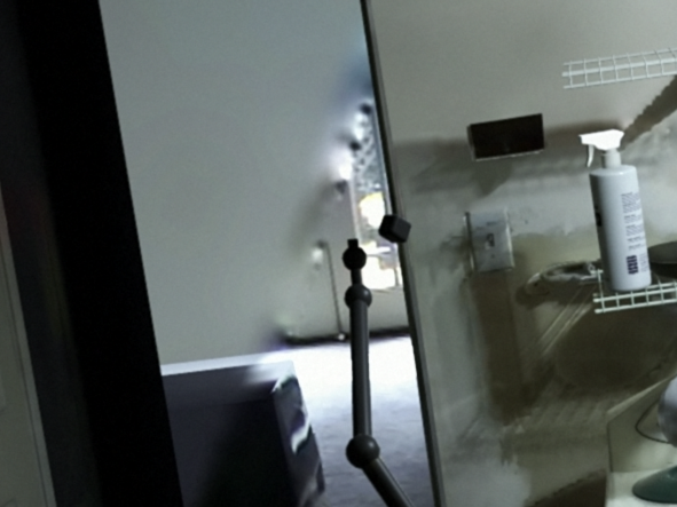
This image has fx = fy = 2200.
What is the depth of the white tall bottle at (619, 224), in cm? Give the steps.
Real size ≈ 21.2 cm
Endpoints: (611, 168), (629, 291)
Size in the image = √((629 - 611)² + (291 - 168)²) = 124 px
Depth = focal length · real size / size in the image = 2200 · 21.2 / 124 = 376.1 cm
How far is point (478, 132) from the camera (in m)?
3.99
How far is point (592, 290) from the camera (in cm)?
406.7
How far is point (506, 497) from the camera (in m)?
4.16
